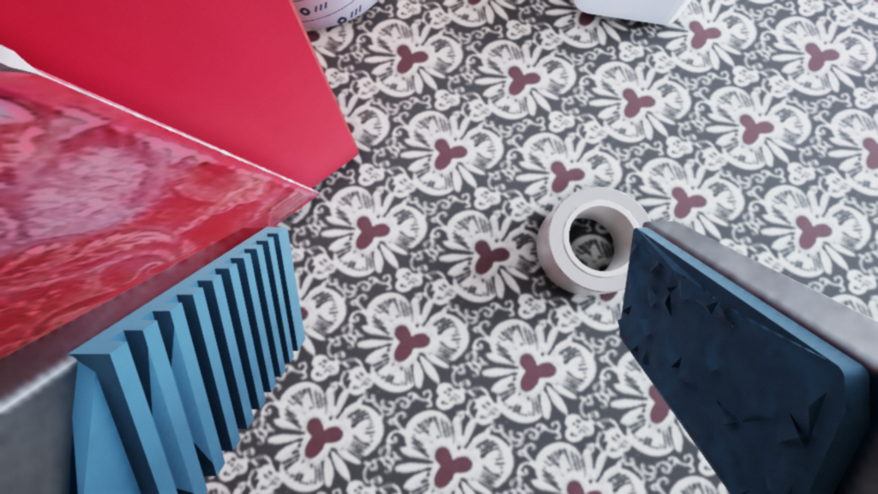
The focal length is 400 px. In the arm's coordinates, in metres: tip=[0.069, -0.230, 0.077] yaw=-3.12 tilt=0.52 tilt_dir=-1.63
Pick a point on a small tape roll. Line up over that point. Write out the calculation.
Small tape roll: pixel (552, 262)
Where the gripper would land: (448, 302)
Gap right in the picture: about 0.038 m
Gap up in the picture: about 0.013 m
Picture right, in the arm's axes = (cos(yaw), sin(yaw)) = (cos(-3.12), sin(-3.12)) = (-1.000, -0.022)
Picture up, in the arm's axes = (-sin(yaw), cos(yaw)) = (0.022, -1.000)
Move = gap right * picture right + gap up * picture up = 0.038 * (-1.000, -0.022) + 0.013 * (0.022, -1.000) = (-0.038, -0.014) m
Goal = tip + move = (0.069, -0.230) + (-0.038, -0.014) = (0.031, -0.244) m
Length of the move = sqrt((-0.038)^2 + (-0.014)^2) = 0.040 m
Lined up before the move (within 0.02 m)? 0.040 >= 0.02, so no
